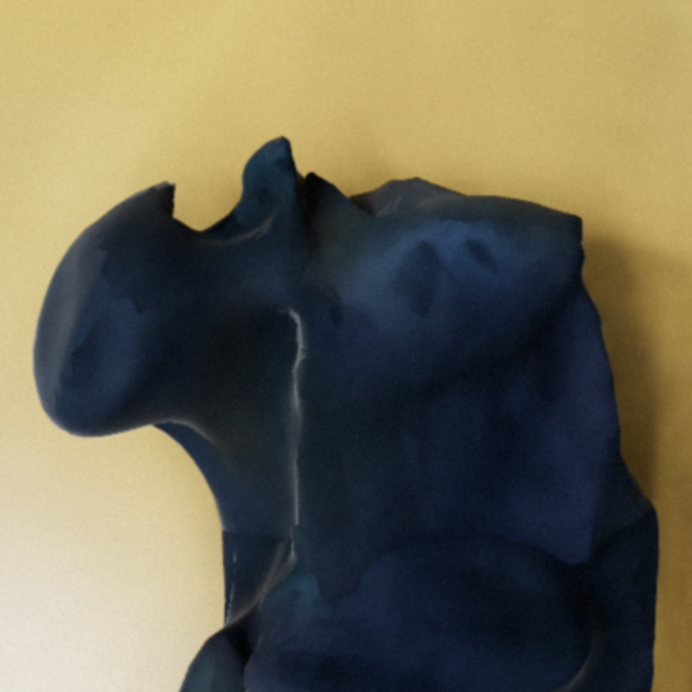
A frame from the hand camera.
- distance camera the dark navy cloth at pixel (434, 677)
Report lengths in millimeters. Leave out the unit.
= 225
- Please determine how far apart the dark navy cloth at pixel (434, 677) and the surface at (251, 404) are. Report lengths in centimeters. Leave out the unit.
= 6.7
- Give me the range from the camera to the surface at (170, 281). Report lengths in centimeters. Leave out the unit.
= 22.9
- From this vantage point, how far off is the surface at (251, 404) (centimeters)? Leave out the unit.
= 25.4
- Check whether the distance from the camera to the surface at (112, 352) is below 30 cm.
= yes
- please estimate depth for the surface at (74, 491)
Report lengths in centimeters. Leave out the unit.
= 29.7
